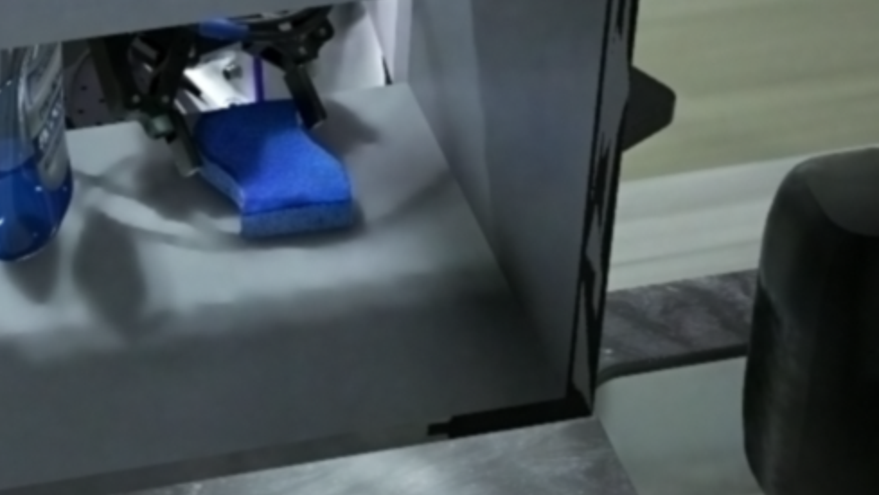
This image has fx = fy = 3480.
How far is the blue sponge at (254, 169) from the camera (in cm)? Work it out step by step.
Actual span ≈ 8.4 cm
Endpoints: (201, 176), (336, 159)
Span in pixels = √((336 - 201)² + (176 - 159)²) = 136 px
Distance = focal length · actual span / span in pixels = 3480 · 8.4 / 136 = 214.9 cm
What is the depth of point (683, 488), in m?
2.820
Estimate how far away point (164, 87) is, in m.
2.108
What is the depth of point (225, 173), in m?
2.121
